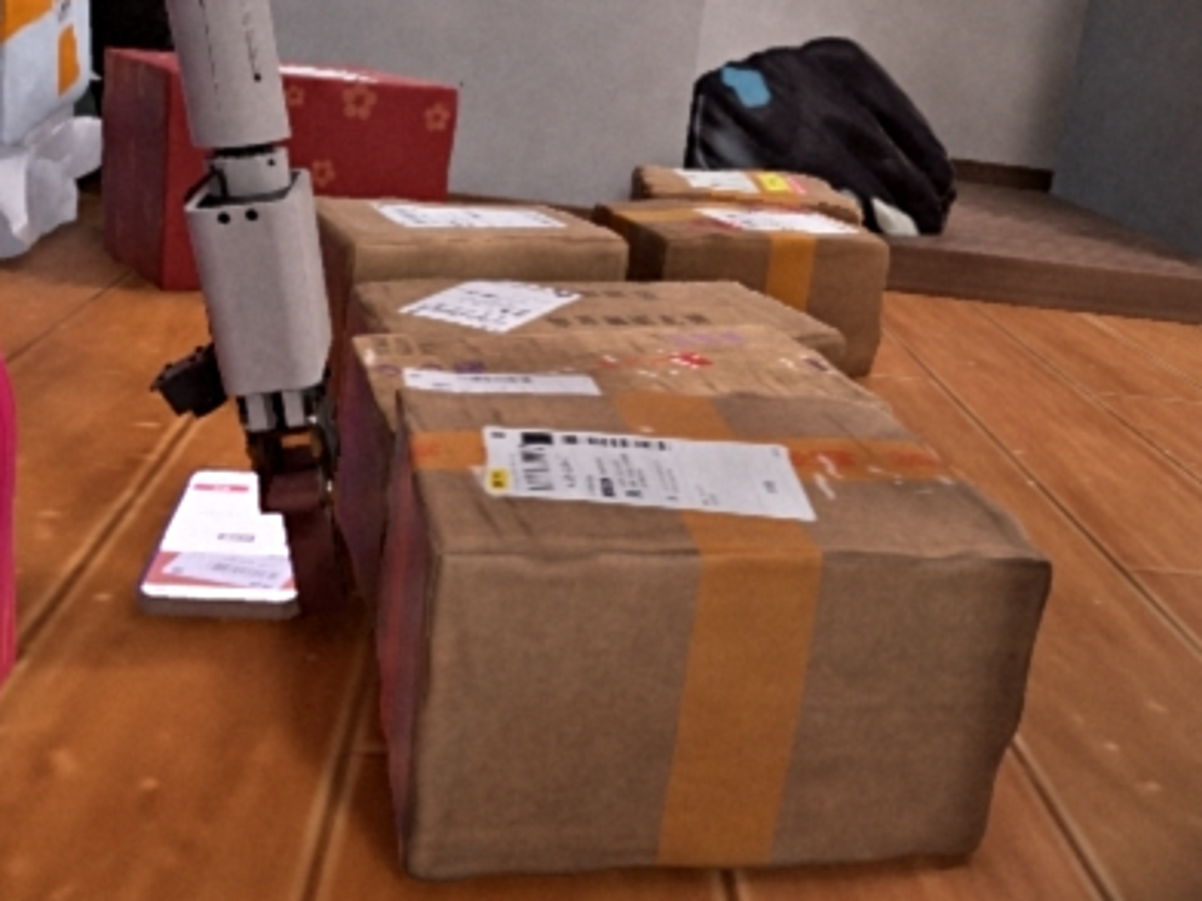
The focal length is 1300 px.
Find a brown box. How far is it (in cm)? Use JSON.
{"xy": [584, 568], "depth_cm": 44.0}
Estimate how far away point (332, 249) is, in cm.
90.4
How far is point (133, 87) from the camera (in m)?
1.15
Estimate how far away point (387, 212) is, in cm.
98.5
